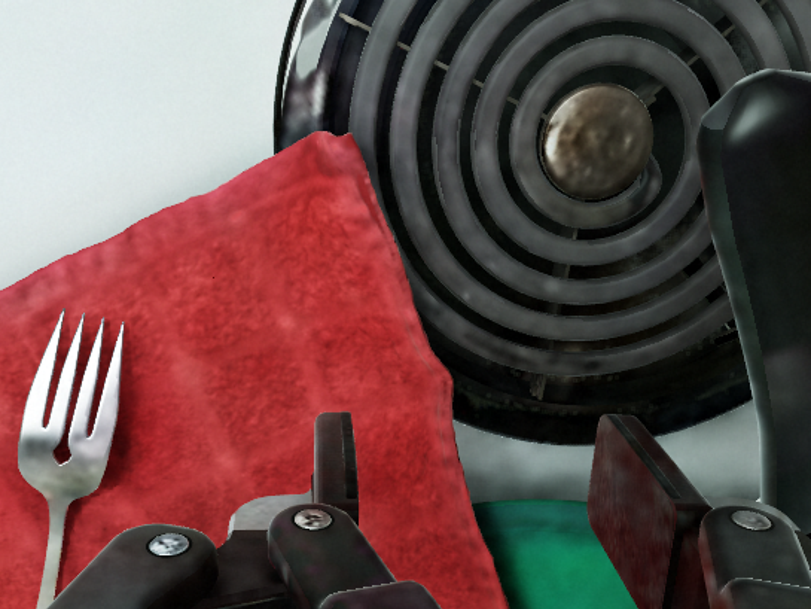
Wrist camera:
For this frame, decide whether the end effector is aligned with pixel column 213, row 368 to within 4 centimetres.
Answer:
Nope
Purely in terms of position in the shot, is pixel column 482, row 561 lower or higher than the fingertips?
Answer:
Lower
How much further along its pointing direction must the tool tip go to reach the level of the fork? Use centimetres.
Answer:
Approx. 9.0 centimetres
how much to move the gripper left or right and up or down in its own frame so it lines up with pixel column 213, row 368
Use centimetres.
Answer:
Left by 5.8 centimetres, down by 1.9 centimetres
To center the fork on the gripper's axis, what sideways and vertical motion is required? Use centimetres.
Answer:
Left by 9.8 centimetres, down by 4.5 centimetres
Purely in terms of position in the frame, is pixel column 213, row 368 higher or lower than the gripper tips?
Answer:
Higher
